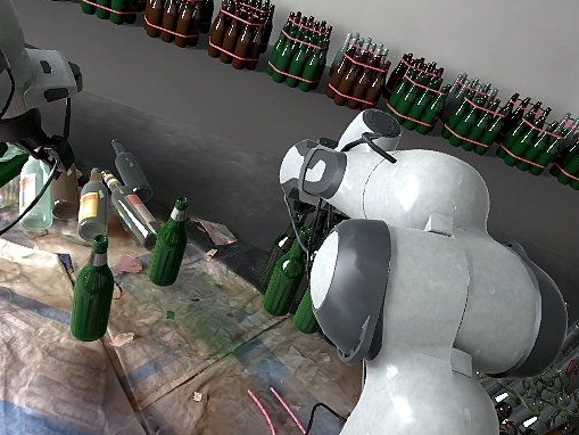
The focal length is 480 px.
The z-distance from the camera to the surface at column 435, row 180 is 43.3 cm.
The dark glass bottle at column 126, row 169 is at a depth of 141.2 cm.
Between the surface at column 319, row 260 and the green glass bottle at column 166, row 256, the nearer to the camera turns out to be the surface at column 319, row 260.
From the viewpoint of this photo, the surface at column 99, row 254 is 89.5 cm away.
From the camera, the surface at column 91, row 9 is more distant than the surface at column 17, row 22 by 183.7 cm.
